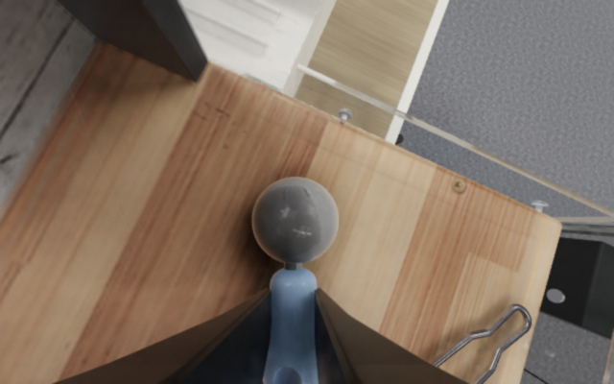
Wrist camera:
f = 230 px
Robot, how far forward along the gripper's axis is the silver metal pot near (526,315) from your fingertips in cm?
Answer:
0.8 cm more.
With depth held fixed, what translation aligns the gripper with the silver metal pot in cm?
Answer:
11.3 cm to the right and 2.5 cm down.
